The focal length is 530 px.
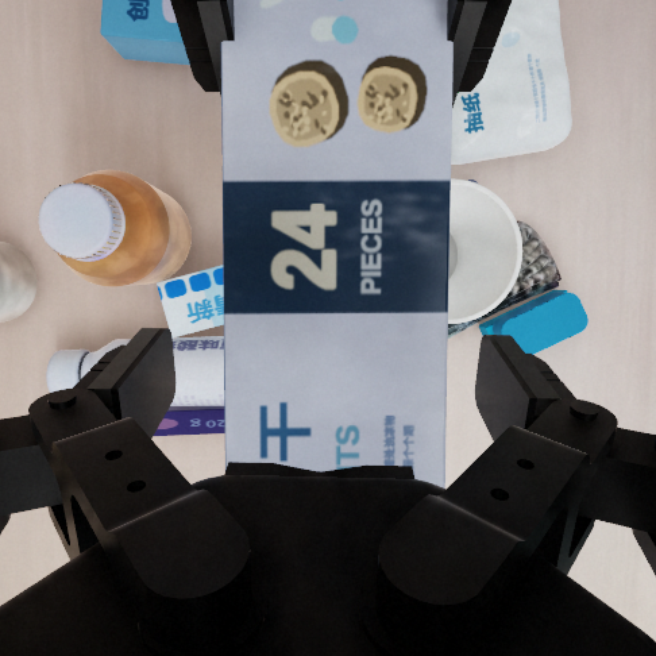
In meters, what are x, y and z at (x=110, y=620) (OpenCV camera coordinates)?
(-0.025, 0.033, 0.062)

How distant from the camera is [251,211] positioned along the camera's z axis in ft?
0.419

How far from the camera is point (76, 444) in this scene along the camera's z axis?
82 millimetres

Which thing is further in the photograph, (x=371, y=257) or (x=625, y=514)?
(x=371, y=257)

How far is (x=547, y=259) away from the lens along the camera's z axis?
383 millimetres

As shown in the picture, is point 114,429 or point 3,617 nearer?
point 3,617

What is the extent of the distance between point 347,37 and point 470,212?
203mm

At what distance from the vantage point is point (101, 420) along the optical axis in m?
0.098

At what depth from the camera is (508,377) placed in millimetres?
123

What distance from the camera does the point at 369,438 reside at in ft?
0.439

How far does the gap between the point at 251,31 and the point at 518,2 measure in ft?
0.967

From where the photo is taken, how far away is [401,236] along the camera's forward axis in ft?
0.422

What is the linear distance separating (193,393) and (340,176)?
26.0 centimetres

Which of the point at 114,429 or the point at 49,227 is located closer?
the point at 114,429

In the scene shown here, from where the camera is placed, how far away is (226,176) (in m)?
0.127

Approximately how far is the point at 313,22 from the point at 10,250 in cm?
33.4

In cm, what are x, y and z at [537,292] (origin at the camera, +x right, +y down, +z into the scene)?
(15.5, -2.7, 39.1)
